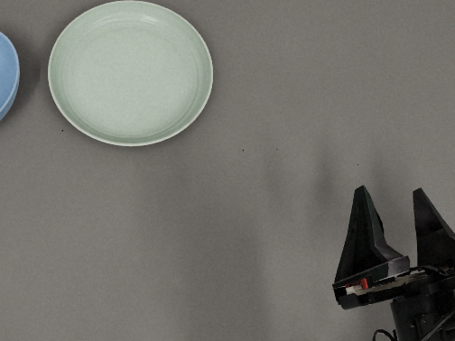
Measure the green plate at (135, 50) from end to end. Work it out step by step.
Physical size ≈ 20.0 cm
Opposite edges: (47, 73), (213, 73)
Size in pixels = 213 − 47 = 166 px
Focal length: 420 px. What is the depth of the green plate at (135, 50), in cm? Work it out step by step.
Depth = focal length × physical size / size in pixels = 420 × 20.0 / 166 = 50.6 cm
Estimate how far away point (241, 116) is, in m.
0.530
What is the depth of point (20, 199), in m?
0.412
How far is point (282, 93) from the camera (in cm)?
56.1
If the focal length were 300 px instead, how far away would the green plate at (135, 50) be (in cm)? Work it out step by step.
Depth = focal length × physical size / size in pixels = 300 × 20.0 / 166 = 36.1 cm
